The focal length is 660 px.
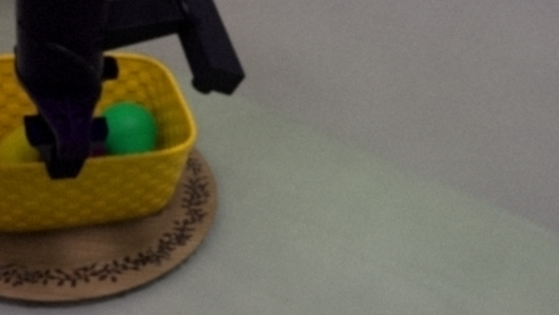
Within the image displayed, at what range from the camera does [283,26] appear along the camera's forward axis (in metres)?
0.85

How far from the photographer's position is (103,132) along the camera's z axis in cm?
48.7

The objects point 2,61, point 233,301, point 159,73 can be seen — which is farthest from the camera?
point 159,73

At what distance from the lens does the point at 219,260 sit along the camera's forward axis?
0.68m

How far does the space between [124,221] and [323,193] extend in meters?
0.24

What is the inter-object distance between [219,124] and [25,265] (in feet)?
1.08

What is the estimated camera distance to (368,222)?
77.1 centimetres

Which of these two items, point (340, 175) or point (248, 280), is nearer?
point (248, 280)

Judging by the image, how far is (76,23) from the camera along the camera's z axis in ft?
1.40

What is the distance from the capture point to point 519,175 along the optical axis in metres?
0.81

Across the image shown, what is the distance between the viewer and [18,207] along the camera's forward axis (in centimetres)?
61.8

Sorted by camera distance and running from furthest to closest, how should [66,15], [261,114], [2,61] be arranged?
[261,114] → [2,61] → [66,15]

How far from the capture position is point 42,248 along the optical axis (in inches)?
25.42

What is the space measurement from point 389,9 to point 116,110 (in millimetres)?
333

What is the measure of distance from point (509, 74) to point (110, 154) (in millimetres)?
457

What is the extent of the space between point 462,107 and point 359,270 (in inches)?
9.69

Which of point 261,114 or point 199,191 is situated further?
point 261,114

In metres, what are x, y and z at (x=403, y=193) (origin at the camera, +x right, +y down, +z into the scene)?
(0.157, 0.046, 0.827)

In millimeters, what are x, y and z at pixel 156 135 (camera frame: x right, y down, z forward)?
(-136, -24, 744)

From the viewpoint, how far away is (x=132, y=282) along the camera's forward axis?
24.41 inches

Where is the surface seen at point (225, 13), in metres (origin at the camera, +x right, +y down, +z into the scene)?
(-0.070, -0.189, 0.880)

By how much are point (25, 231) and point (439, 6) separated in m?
0.50
